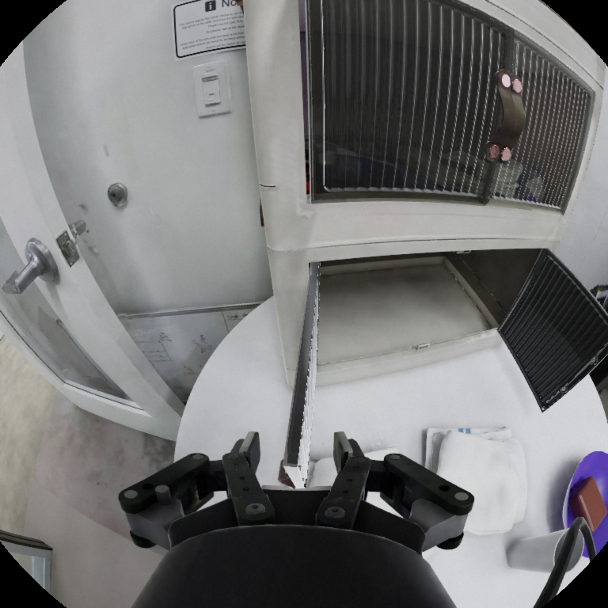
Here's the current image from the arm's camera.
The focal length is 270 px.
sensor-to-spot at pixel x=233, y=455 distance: 5 in.
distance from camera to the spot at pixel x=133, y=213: 22 in.
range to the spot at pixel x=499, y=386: 16 in.
